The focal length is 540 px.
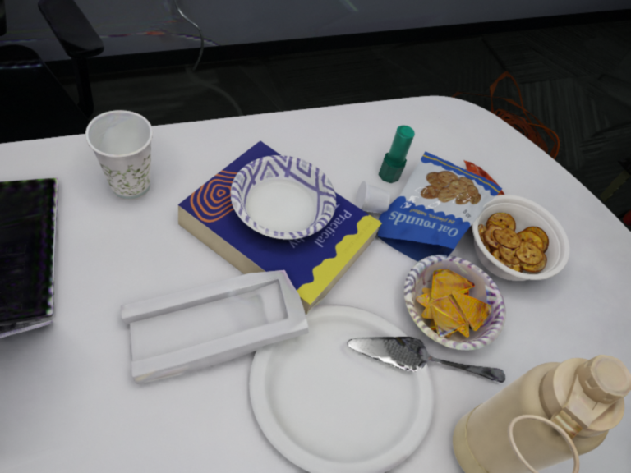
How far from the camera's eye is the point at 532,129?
215.8cm

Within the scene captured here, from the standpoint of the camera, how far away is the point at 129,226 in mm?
795

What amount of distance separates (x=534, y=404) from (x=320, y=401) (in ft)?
0.898

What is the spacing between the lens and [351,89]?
7.073 ft

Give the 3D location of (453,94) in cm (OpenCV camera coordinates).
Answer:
(57.5, -59.5, 223.7)

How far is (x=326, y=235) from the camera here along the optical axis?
2.580 feet

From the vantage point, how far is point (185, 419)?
65.6 cm

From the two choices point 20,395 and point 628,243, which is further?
point 628,243

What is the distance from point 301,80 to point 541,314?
5.130ft

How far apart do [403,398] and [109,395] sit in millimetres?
373

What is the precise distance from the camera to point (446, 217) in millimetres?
829

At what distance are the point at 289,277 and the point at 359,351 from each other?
0.453 ft

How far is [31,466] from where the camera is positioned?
60.3cm

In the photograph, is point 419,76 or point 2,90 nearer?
point 2,90

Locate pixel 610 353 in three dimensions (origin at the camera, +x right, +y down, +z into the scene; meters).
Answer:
(0.441, 0.175, 0.800)

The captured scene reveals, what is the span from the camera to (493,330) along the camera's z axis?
74.8 cm

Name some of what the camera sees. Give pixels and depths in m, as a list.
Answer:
- patterned bowl (296, 210): 0.800 m
- white container (215, 314): 0.711 m
- paper cup (129, 137): 0.800 m
- white plate (364, 400): 0.701 m
- snack bag (429, 220): 0.830 m
- round brown snack (501, 216): 0.873 m

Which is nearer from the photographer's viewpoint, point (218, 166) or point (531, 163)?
point (218, 166)
